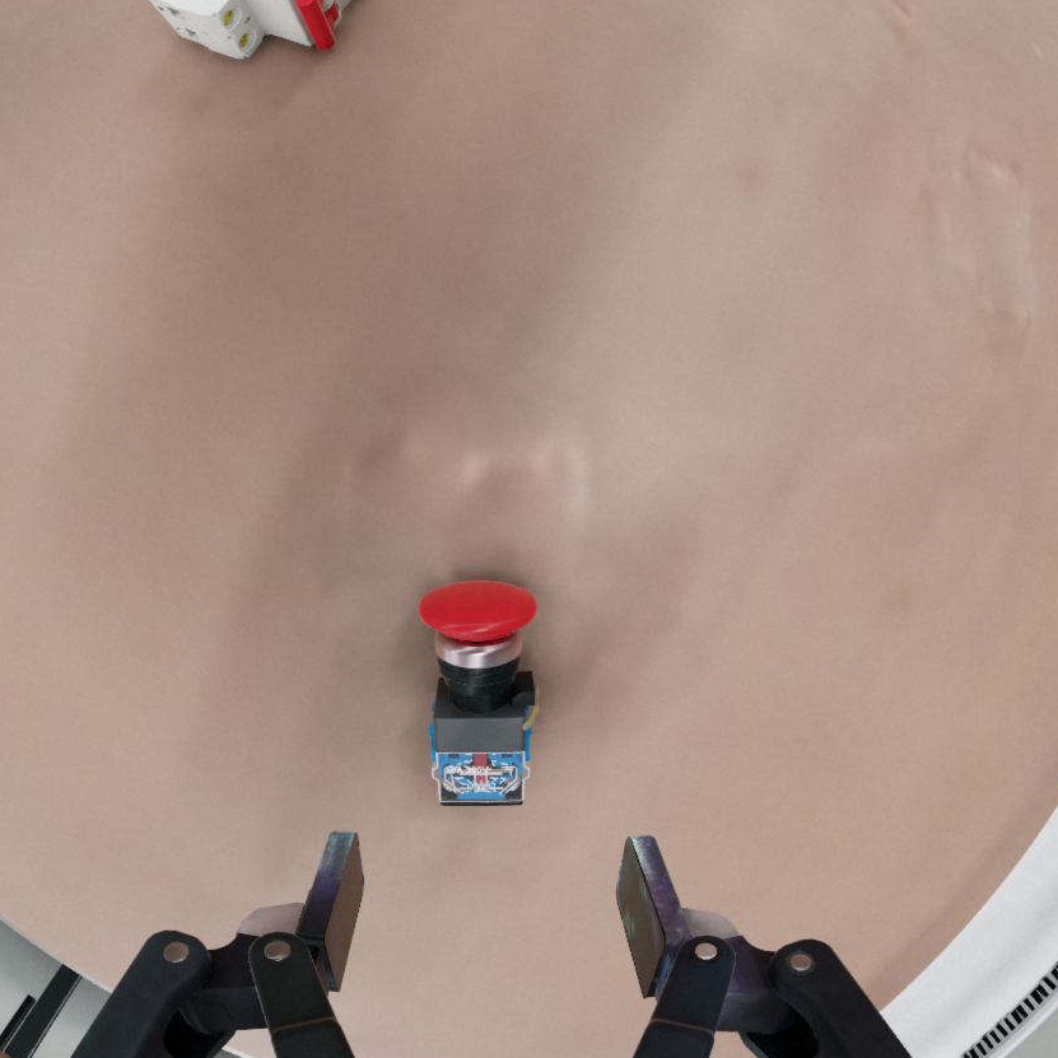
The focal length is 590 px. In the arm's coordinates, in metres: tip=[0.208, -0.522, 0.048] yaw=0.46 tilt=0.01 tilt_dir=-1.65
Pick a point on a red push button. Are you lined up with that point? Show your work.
Red push button: at (461, 616)
Going straight down, the gripper lands at: (486, 740)
Gap right in the picture ≈ -0.008 m
Gap up in the picture ≈ 0.046 m
Picture right, in the arm's axes = (cos(yaw), sin(yaw)) = (cos(0.46), sin(0.46)) = (0.896, 0.444)
Picture up, in the arm's axes = (-sin(yaw), cos(yaw)) = (-0.444, 0.896)
Move = gap right × picture right + gap up × picture up = -0.008 × (0.896, 0.444) + 0.046 × (-0.444, 0.896) = (-0.028, 0.038) m
Target = tip + move = (0.208, -0.522) + (-0.028, 0.038) = (0.180, -0.484) m
Length of the move = √((-0.028)² + 0.038²) = 0.047 m
Lined up (within 0.02 m)? 0.047 ≥ 0.02, so no
